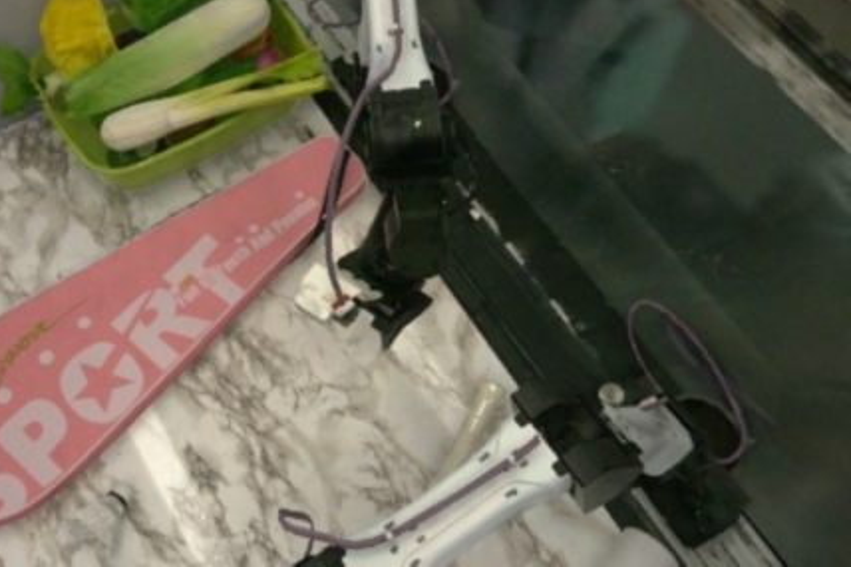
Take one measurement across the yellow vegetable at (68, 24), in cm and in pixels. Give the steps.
True size: about 8.8 cm
Opposite edges: (43, 37), (103, 8)
Apparent size = sqrt((103 - 43)^2 + (37 - 8)^2) = 67 px
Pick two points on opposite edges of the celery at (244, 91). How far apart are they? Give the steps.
True size: about 30.3 cm
Opposite edges: (101, 132), (322, 69)
Apparent size = sqrt((322 - 101)^2 + (132 - 69)^2) = 230 px
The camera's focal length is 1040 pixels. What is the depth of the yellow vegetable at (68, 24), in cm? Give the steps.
Depth = focal length * true size / apparent size = 1040 * 8.8 / 67 = 136.6 cm
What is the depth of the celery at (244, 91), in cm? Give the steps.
Depth = focal length * true size / apparent size = 1040 * 30.3 / 230 = 137.0 cm
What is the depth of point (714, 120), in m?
1.438
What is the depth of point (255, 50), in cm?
144.9
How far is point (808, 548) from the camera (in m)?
1.144
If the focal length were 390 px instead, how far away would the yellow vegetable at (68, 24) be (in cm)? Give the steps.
Depth = focal length * true size / apparent size = 390 * 8.8 / 67 = 51.2 cm
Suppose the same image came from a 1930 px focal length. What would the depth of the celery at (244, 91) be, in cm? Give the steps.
Depth = focal length * true size / apparent size = 1930 * 30.3 / 230 = 254.3 cm
